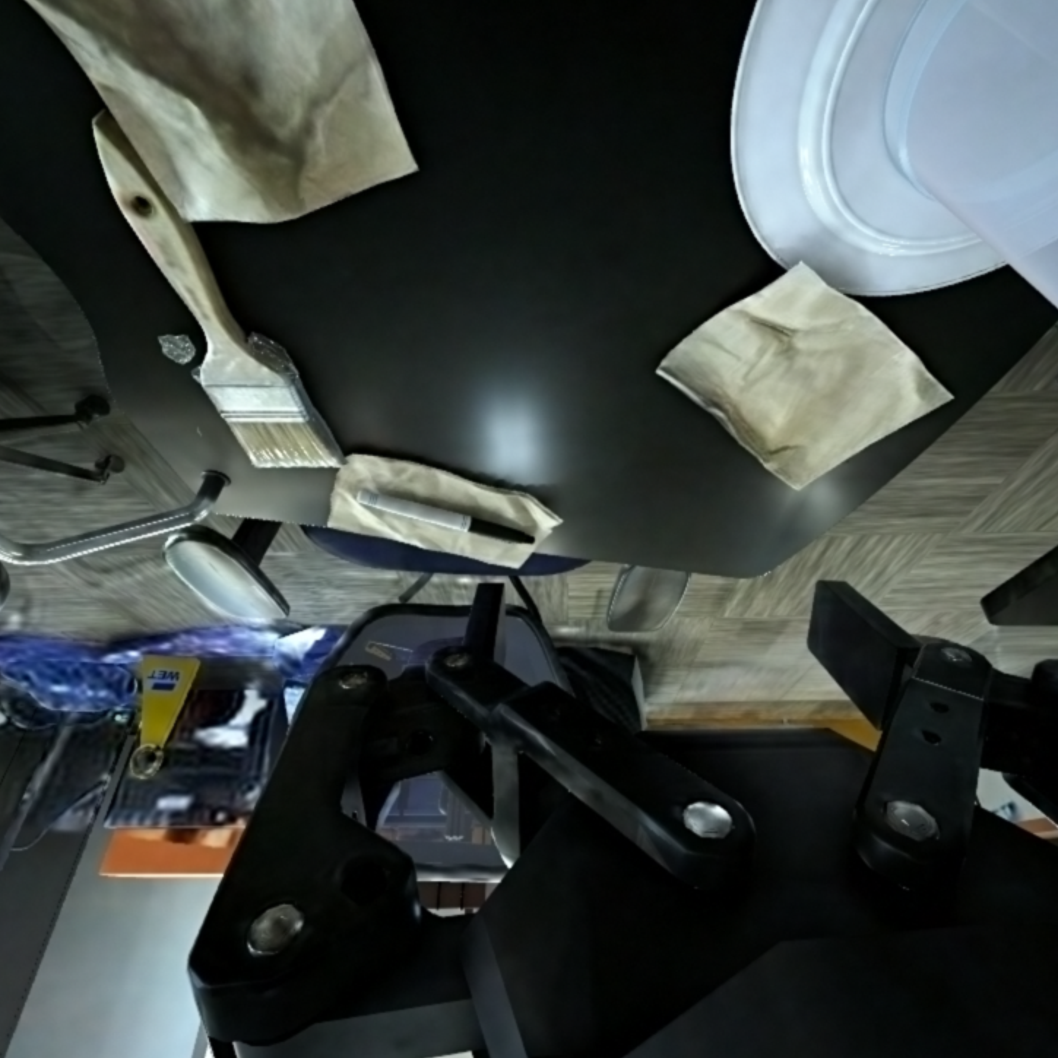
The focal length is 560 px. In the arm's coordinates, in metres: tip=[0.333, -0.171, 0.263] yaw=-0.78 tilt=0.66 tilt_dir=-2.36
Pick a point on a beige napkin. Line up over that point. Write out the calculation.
Beige napkin: at (835, 386)
Where the gripper would land: (609, 255)
Offset right in the picture: about 0.141 m
Offset up in the picture: about -0.079 m
Picture right, in the arm's axes = (cos(yaw), sin(yaw)) = (cos(-0.78), sin(-0.78)) = (0.711, -0.703)
Picture up, in the arm's axes = (-sin(yaw), cos(yaw)) = (0.703, 0.711)
Move = offset right * picture right + offset up * picture up = 0.141 * (0.711, -0.703) + (-0.079) * (0.703, 0.711) = (0.045, -0.155) m
Goal = tip + move = (0.333, -0.171) + (0.045, -0.155) = (0.378, -0.326) m
Length of the move = sqrt(0.045^2 + (-0.155)^2) = 0.161 m
Lined up to begin with (within 0.02 m)? 0.161 >= 0.02, so no
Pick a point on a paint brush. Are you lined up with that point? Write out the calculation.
Paint brush: at (255, 395)
Where the gripper would land: (609, 255)
Offset right in the picture: about -0.196 m
Offset up in the picture: about -0.074 m
Picture right, in the arm's axes = (cos(yaw), sin(yaw)) = (cos(-0.78), sin(-0.78)) = (0.711, -0.703)
Picture up, in the arm's axes = (-sin(yaw), cos(yaw)) = (0.703, 0.711)
Move = offset right * picture right + offset up * picture up = -0.196 * (0.711, -0.703) + (-0.074) * (0.703, 0.711) = (-0.191, 0.085) m
Goal = tip + move = (0.333, -0.171) + (-0.191, 0.085) = (0.142, -0.086) m
Length of the move = sqrt((-0.191)^2 + 0.085^2) = 0.209 m
Lined up (within 0.02 m)? 0.209 >= 0.02, so no
